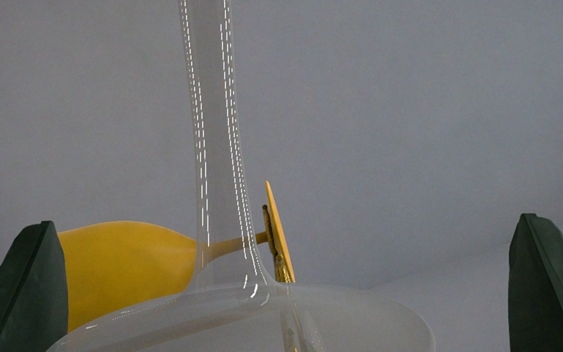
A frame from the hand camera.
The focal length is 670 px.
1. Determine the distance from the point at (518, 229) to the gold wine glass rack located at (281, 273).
0.256m.
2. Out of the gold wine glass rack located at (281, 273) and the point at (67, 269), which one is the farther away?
The point at (67, 269).
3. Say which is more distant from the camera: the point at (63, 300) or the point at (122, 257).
The point at (122, 257).
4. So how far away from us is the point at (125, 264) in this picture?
0.439m.
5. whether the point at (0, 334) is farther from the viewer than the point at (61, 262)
No.
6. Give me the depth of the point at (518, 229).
0.131m.
